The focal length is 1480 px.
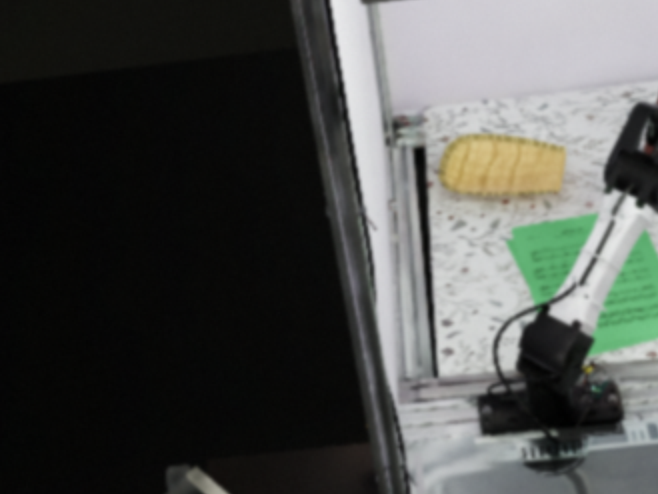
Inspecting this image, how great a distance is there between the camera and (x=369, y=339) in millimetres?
1651

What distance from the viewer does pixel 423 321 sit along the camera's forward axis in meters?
2.34

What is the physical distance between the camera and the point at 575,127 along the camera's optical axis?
260.4cm

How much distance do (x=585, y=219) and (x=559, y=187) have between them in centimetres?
7.7

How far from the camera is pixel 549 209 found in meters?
2.44

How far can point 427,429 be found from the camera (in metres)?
2.10

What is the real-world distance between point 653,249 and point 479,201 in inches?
12.31

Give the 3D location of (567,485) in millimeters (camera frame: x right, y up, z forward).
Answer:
(320, -320, 1983)

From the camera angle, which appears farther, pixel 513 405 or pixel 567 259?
pixel 567 259

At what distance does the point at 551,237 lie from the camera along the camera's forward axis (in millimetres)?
2379

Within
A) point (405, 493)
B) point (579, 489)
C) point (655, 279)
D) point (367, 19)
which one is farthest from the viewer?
point (367, 19)

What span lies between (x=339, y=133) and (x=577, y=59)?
130.2cm

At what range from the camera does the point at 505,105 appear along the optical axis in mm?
2684

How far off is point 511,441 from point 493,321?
24.5 centimetres

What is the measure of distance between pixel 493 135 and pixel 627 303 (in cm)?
45.7

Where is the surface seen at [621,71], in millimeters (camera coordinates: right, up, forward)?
(534, 322, 2695)

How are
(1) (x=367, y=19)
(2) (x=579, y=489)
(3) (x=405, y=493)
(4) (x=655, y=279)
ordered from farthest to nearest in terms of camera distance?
(1) (x=367, y=19) > (4) (x=655, y=279) > (2) (x=579, y=489) > (3) (x=405, y=493)

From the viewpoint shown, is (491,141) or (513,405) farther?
(491,141)

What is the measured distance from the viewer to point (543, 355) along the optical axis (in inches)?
78.97

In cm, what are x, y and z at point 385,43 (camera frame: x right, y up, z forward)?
(10.0, 36.6, 264.9)

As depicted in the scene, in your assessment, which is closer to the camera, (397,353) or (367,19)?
(397,353)

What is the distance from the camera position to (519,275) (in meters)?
2.32

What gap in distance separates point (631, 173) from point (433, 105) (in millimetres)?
779
